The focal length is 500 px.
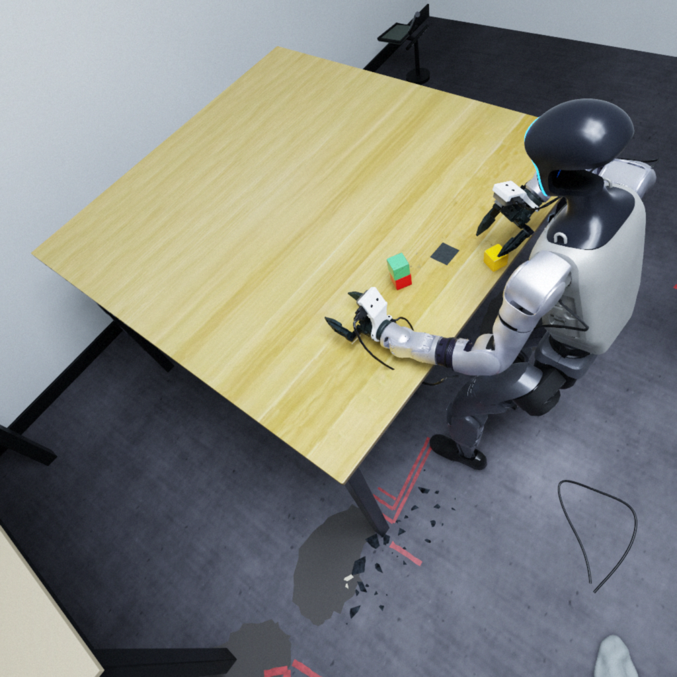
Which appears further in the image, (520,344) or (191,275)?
(191,275)

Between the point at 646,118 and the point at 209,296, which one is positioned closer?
the point at 209,296

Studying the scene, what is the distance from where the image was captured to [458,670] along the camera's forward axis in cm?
144.8

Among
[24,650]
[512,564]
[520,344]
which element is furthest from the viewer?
[512,564]

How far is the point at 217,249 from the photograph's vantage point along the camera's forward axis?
1.404m

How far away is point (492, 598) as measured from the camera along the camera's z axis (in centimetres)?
152.4

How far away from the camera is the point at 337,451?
1034 mm

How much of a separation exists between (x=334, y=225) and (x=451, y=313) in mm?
426

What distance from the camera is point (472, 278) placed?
119.3 cm

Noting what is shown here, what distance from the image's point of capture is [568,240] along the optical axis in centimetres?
81.4

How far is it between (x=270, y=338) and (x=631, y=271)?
0.766 metres

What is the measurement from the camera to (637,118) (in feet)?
8.031

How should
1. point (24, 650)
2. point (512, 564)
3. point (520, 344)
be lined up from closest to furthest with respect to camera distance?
1. point (520, 344)
2. point (24, 650)
3. point (512, 564)

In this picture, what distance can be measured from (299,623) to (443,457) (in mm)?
714

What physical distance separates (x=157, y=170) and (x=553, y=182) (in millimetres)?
1280

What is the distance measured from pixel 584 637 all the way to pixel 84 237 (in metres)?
1.885

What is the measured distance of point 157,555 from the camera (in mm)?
1782

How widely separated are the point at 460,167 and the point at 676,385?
1115mm

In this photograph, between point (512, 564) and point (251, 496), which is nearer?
point (512, 564)

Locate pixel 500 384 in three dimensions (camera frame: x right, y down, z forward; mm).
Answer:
(374, 106, 1157)

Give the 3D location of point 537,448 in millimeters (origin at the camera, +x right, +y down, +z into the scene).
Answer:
(684, 379, 1728)

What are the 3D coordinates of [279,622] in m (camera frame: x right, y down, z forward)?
(-0.186, 0.904, 1.598)

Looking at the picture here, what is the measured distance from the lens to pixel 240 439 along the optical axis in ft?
6.416
